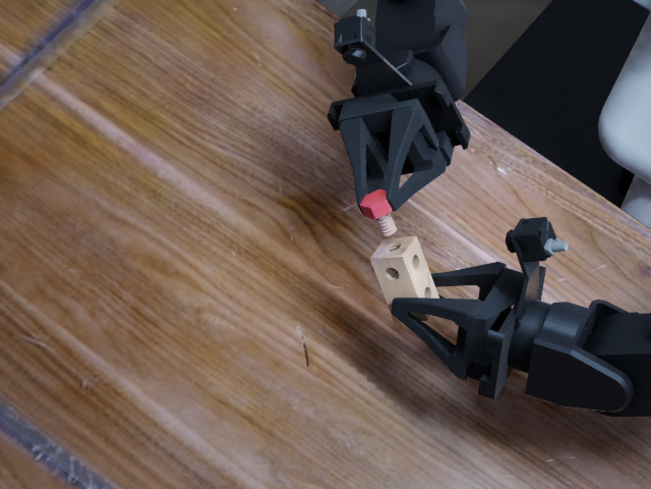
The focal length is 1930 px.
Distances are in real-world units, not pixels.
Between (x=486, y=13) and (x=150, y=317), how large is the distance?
51.32 inches

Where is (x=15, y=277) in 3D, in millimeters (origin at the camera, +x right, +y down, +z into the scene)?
(-266, 28, 1660)

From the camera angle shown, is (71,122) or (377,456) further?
(71,122)

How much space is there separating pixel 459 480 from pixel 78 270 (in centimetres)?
37.4

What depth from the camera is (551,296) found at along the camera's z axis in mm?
1640

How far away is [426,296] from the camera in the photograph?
1.529 meters

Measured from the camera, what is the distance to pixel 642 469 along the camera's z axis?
156.7 centimetres

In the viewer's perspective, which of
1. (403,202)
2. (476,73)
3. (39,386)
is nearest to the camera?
(403,202)

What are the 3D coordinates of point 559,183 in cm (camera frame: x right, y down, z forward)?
(20.5, -5.3, 169.1)

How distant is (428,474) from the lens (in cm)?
156.9

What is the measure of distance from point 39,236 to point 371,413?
332mm

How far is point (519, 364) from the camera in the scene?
1.486 metres

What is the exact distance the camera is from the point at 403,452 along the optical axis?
1578 mm

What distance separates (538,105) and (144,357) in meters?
0.976

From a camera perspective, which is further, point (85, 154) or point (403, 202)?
point (85, 154)

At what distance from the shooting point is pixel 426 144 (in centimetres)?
153.8

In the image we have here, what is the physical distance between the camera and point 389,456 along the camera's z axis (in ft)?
5.173
